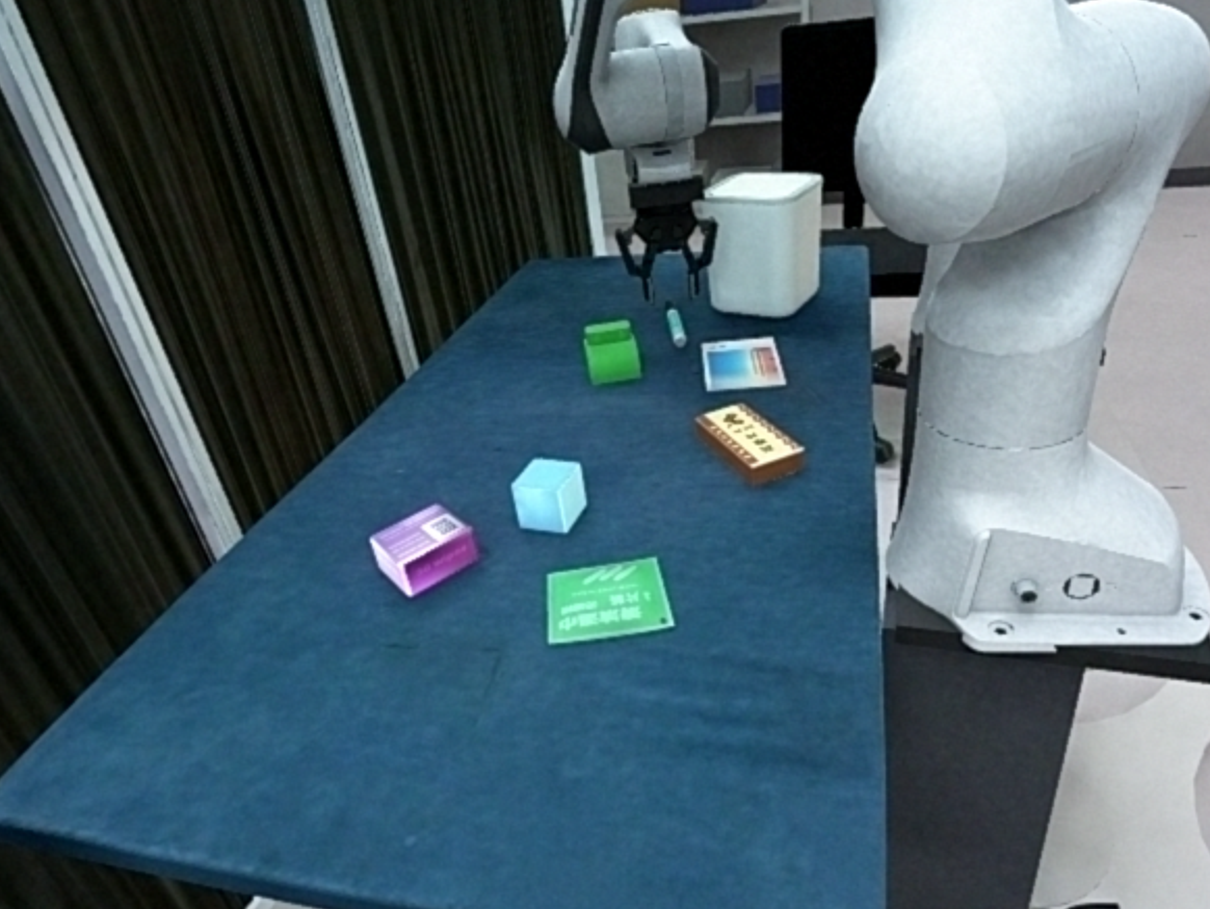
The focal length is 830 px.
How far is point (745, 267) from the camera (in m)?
1.146
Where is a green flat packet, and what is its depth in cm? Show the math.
Position in the image: (589, 608)
Edges: (549, 610), (664, 592)
Span in the image = √((664 − 549)² + (610 − 592)²) = 116 px
Actual span ≈ 9.5 cm
Depth = focal length × actual span ÷ span in the image = 830 × 9.5 ÷ 116 = 68.0 cm
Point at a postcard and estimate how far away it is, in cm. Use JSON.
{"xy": [751, 362], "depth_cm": 104.6}
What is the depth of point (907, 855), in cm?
75.5
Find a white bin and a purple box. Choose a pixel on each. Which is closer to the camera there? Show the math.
White bin: at (776, 244), depth ≈ 110.5 cm
Purple box: at (452, 541), depth ≈ 72.4 cm
Compare the depths: 72.4 < 110.5
Answer: purple box
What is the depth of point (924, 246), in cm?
214.0
